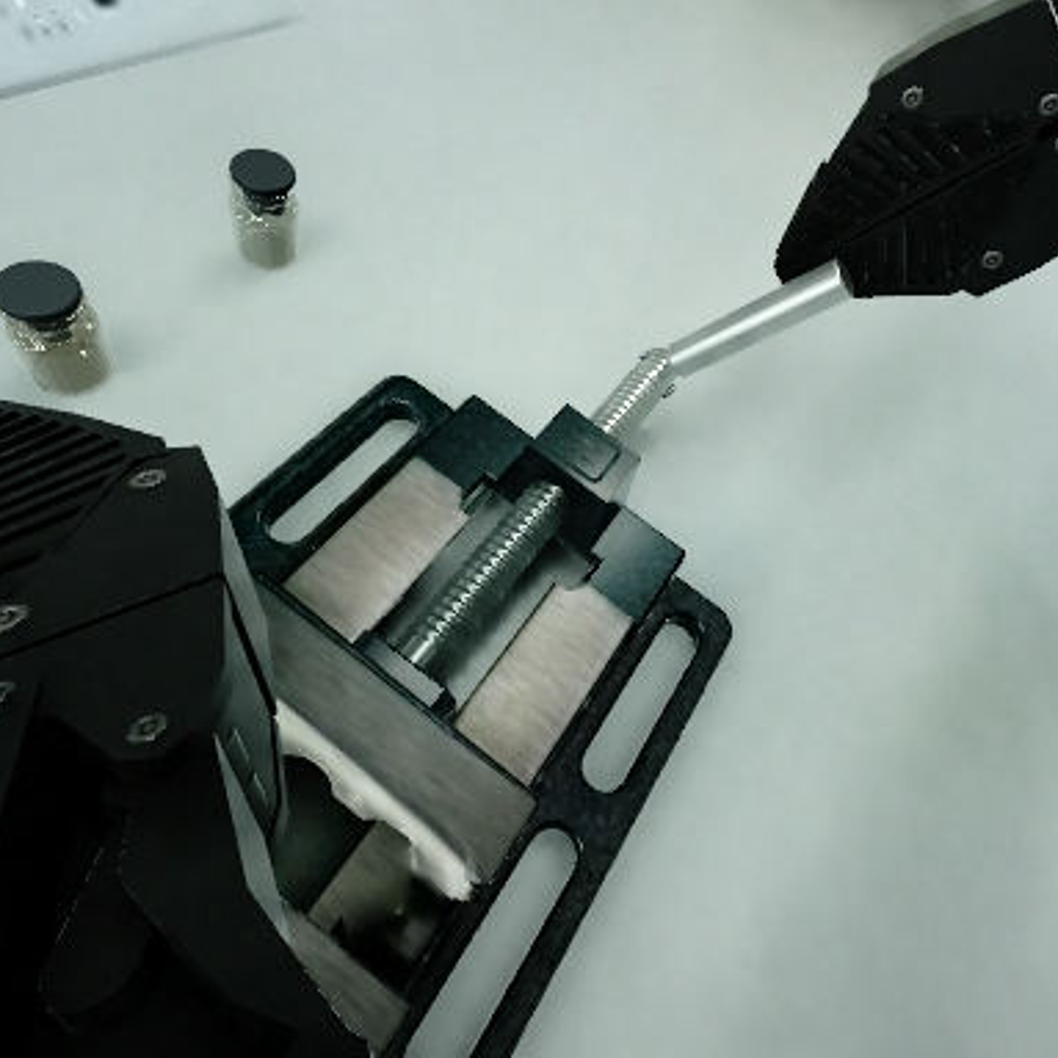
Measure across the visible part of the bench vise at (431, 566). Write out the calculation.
Physical size ≈ 13.7 cm
Opposite edges: (264, 478), (695, 706)
Apparent size = √((695 - 264)² + (706 - 478)²) = 488 px
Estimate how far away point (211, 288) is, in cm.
23.0
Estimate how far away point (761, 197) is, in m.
0.347
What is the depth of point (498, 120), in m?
0.316
